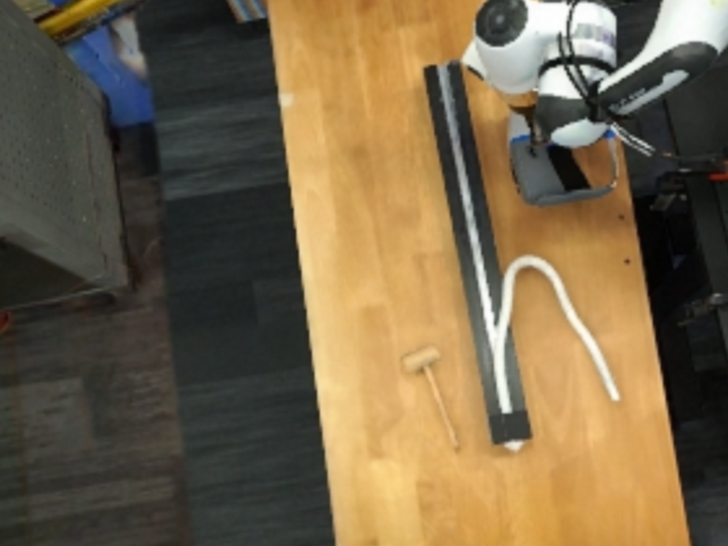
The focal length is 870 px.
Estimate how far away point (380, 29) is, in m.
1.581
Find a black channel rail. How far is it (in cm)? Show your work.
Location: (456, 159)
Edges: (439, 65), (513, 449)
Span in the image = sqrt((513 - 439)**2 + (449 - 65)**2) = 391 px
Actual span ~ 68.4 cm
Distance from the camera = focal length * actual span / span in the image = 870 * 68.4 / 391 = 152.2 cm
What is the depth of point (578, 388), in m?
1.509
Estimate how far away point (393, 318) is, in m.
1.522
